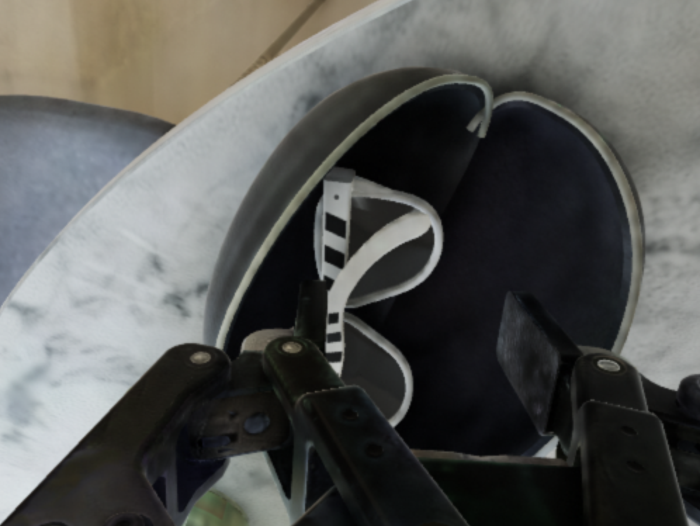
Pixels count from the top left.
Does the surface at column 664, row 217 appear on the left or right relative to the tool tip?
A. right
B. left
A. right
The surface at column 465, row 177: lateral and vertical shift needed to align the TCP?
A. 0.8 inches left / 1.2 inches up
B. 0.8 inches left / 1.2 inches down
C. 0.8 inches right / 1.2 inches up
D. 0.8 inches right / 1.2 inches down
C. 0.8 inches right / 1.2 inches up
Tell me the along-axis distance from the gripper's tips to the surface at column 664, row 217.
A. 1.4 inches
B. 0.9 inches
A. 1.4 inches
